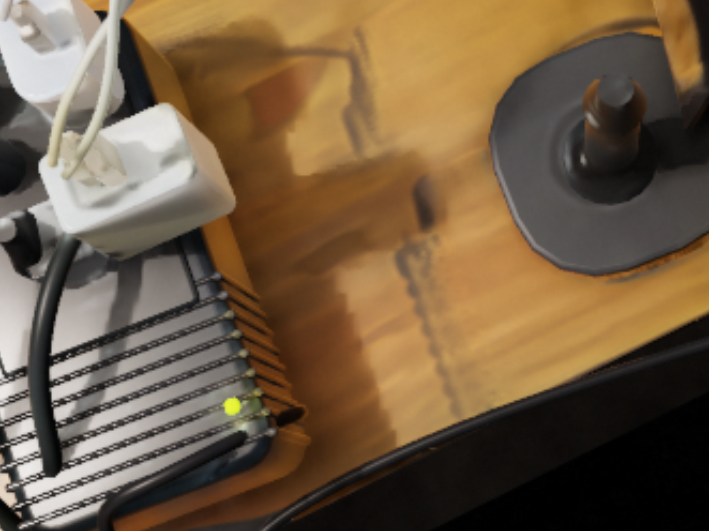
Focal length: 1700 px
camera depth of the white charger located at <129, 206>:
21.3 inches
Euclidean distance the spot at <303, 510> to the white charger located at <129, 206>:
6.0 inches
camera depth of the black stand located at <579, 178>:
24.8 inches
farther from lens, the spot at <303, 510> or the spot at <91, 187>:
the spot at <303, 510>
